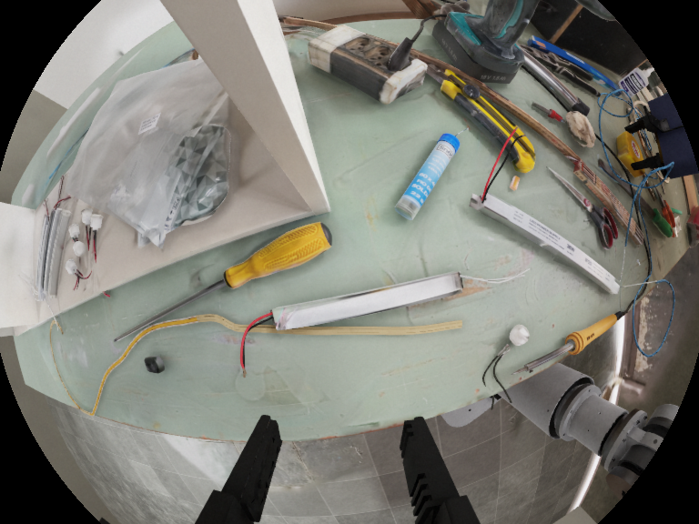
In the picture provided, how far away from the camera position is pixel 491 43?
174mm

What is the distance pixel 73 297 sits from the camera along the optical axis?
0.233m

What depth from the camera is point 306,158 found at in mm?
122

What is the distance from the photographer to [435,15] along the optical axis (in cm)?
20.9

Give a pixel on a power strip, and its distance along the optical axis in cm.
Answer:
(334, 54), 20.6 cm

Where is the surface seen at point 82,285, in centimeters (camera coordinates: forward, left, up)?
(23.2, 43.1, -3.7)

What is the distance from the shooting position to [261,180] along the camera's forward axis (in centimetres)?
22.7

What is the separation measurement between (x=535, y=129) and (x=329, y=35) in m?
0.286

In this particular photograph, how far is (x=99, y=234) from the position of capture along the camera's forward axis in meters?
0.234

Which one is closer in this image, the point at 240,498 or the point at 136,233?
the point at 240,498

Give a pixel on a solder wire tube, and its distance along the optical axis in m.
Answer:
(420, 192), 0.217 m

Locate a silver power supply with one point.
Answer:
(397,297)

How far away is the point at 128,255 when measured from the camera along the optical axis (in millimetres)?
230

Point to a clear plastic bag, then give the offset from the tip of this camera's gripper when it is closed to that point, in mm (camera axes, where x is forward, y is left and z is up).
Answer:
(172, 93), offset (125, 216, 272)

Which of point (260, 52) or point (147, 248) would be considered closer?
point (260, 52)

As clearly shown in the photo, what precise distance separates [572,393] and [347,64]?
67.7 cm

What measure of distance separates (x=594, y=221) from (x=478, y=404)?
885 mm

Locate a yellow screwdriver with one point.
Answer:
(268, 262)

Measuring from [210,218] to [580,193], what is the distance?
45.6 cm

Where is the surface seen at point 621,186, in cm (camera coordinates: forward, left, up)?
(22.2, -45.7, 12.8)

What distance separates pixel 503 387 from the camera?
0.223 meters

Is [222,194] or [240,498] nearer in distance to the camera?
[240,498]
